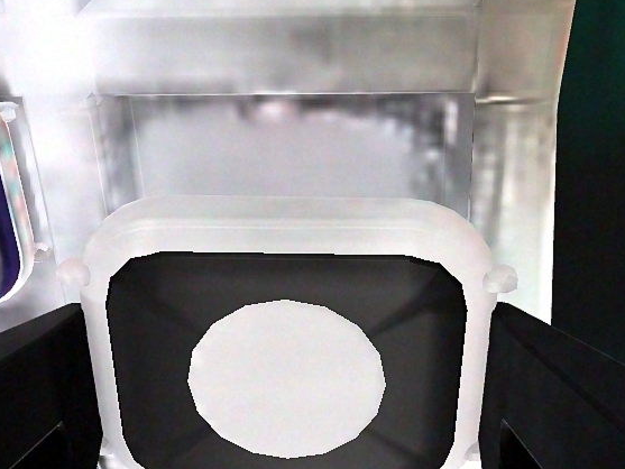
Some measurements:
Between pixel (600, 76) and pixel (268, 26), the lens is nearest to pixel (268, 26).
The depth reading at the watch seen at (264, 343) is 90 millimeters.
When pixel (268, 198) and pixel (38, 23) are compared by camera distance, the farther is pixel (38, 23).
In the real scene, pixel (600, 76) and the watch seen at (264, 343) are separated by 106 millimeters, point to point.
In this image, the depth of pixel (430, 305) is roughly 87 millimeters.
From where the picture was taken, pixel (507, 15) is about 105 millimeters away.
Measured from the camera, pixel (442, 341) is 90 millimeters away.
